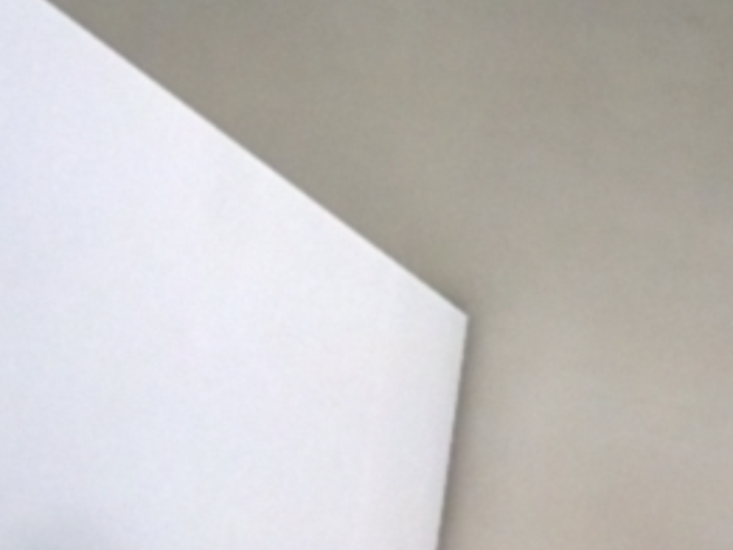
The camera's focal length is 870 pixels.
Q: Which is nearer to us in this shot, the surface at (380, 441) or the surface at (445, 484)?
A: the surface at (380, 441)
Q: Guess how far the surface at (644, 141) is from the lens.
A: 0.302 metres
Q: Please tell me the depth of the surface at (242, 464) as seen from the camera.
A: 0.165 metres
Q: Does the surface at (388, 399) lie farther from the camera than the surface at (608, 262)? Reply YES or NO.
A: NO
